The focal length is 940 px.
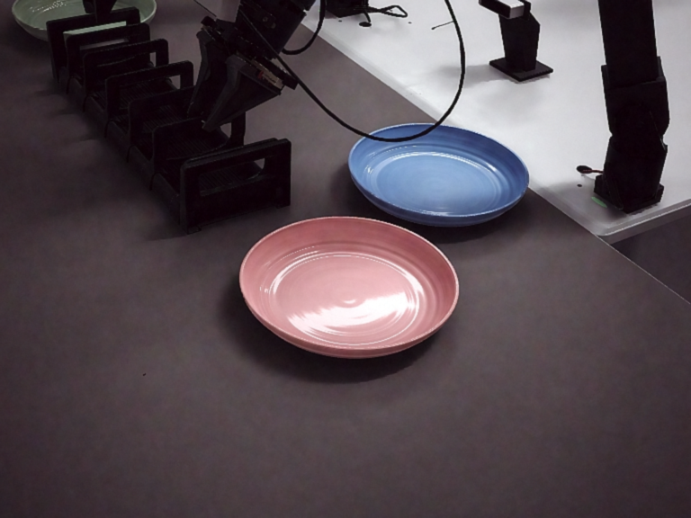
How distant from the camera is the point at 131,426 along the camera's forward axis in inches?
28.74

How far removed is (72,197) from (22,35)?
43.6 centimetres

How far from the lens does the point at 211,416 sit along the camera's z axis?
0.744m

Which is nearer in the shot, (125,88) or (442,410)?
(442,410)

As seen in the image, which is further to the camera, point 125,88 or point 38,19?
point 38,19

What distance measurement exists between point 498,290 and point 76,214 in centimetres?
43.3

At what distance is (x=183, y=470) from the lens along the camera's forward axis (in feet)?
2.289

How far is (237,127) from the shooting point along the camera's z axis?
3.345 feet

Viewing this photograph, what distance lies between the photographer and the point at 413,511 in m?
0.680

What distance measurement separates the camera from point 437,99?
3.990 feet

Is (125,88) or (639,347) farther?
(125,88)

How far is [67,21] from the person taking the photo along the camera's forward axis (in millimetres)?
1167

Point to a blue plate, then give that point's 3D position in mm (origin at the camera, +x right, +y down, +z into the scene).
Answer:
(439, 159), at (108, -115, 1085)

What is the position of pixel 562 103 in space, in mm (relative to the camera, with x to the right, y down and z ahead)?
(283, -202, 1223)

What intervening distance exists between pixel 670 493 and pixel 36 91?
0.874m

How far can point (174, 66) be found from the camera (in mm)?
1084

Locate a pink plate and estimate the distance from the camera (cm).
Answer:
(342,284), 88.3 cm

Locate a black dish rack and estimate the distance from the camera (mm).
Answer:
(136, 120), 1022 mm

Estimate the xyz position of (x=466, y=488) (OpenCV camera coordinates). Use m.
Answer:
(0.090, 0.171, 0.700)
